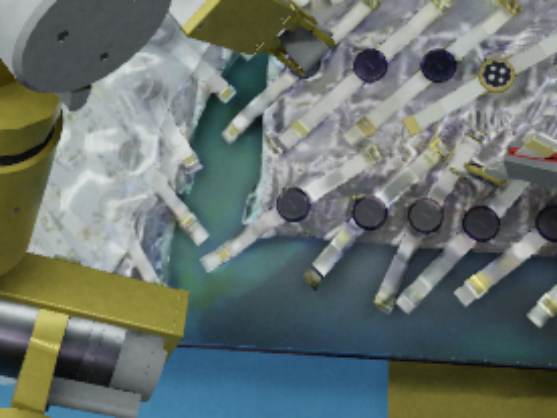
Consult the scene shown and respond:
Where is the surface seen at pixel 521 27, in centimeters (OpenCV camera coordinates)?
(24.6, -18.5, 76.6)

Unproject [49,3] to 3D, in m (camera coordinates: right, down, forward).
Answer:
(-0.067, -0.060, 0.215)

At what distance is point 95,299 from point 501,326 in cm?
44.9

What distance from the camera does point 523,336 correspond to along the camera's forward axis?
75.6 centimetres

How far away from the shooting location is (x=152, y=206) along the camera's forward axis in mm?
818

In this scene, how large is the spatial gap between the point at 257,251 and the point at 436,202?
0.193 metres

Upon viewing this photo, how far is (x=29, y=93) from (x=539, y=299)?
0.583 meters

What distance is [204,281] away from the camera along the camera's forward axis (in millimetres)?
817

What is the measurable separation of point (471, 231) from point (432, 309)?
0.089m

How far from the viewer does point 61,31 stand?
0.229 meters

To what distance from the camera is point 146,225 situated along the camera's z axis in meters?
0.817

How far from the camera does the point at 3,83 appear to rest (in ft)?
1.013

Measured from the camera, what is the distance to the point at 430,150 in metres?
0.769

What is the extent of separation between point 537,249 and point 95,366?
452mm

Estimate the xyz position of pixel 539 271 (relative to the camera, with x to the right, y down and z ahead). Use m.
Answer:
(0.254, 0.059, 0.758)

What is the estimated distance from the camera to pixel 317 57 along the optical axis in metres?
0.519

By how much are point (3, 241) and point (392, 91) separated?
0.503 meters

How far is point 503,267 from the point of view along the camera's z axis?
0.748m
